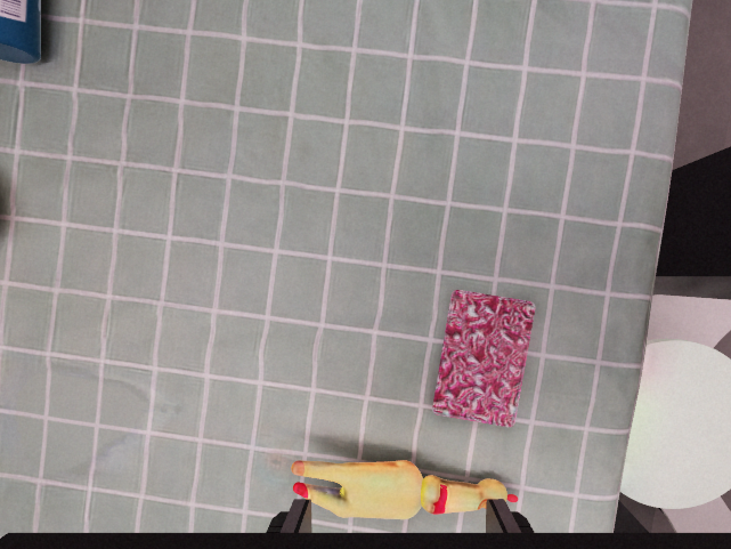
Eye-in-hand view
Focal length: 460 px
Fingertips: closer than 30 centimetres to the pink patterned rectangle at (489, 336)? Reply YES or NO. YES
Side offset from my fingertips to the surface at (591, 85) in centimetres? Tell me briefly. Maybe 12.9 centimetres right.
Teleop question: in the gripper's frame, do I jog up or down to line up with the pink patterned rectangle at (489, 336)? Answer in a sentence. In the end effector's frame, the vertical direction toward the pink patterned rectangle at (489, 336) is up.
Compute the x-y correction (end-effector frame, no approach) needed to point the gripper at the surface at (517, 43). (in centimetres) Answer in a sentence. Go 8.1 centimetres right and 25.5 centimetres up.
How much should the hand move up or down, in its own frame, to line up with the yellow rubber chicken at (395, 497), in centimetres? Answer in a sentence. The up/down move of the end effector in its own frame that lines it up with the yellow rubber chicken at (395, 497) is 4.0 centimetres down.
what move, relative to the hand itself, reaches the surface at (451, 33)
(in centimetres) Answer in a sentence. Move the gripper 3.8 centimetres right, 26.3 centimetres up and 12.6 centimetres forward.
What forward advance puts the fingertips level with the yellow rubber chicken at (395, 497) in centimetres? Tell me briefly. The yellow rubber chicken at (395, 497): 9.7 centimetres.
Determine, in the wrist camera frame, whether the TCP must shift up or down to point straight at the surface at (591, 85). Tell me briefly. Direction: up.
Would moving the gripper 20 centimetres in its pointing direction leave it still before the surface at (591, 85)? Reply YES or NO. NO
